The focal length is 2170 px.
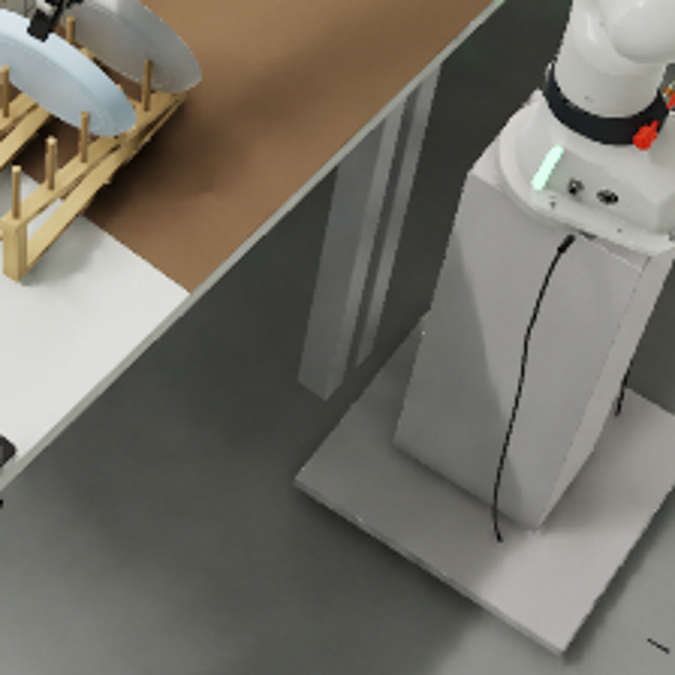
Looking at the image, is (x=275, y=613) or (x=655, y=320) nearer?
(x=275, y=613)

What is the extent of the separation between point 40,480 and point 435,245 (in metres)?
0.692

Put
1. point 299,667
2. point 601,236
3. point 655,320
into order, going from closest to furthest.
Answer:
point 601,236
point 299,667
point 655,320

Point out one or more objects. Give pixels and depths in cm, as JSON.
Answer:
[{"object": "wooden plate rack", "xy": [19, 263], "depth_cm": 213.6}, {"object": "light blue plate", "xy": [58, 82], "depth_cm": 208.7}]

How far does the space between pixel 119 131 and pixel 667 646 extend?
1.155 m

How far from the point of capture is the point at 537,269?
249.8 cm

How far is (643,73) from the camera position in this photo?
2248mm

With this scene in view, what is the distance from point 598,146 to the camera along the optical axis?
2.330m

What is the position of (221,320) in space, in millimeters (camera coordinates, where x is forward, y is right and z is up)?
(3066, -163, 23)

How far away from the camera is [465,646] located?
283.9 centimetres

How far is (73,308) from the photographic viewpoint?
2.155m

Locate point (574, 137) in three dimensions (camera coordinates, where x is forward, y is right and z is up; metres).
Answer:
(2.334, 0.252, 0.214)

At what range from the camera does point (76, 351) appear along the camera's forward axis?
212.9 cm

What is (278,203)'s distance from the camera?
2.254m

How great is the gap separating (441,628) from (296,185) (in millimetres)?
806

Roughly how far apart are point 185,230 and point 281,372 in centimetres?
83.0

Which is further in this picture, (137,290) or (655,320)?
(655,320)

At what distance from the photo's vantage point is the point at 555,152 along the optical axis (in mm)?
2344
